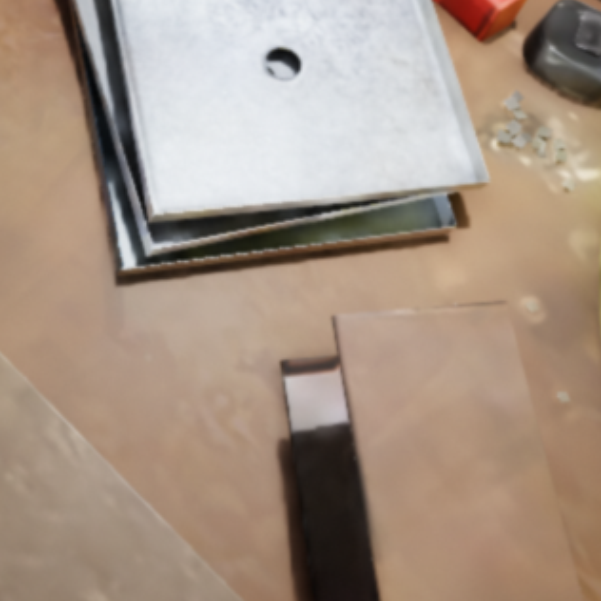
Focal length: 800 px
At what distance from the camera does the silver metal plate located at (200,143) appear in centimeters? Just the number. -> 53.0
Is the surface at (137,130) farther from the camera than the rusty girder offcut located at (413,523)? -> yes
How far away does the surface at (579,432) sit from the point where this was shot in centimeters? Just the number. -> 56.3
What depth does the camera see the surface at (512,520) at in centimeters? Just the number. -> 41.8
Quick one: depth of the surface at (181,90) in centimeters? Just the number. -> 54.1
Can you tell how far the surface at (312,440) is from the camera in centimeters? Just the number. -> 50.3
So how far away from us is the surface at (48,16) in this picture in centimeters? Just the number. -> 56.9
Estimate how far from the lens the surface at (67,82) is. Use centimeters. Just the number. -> 55.3
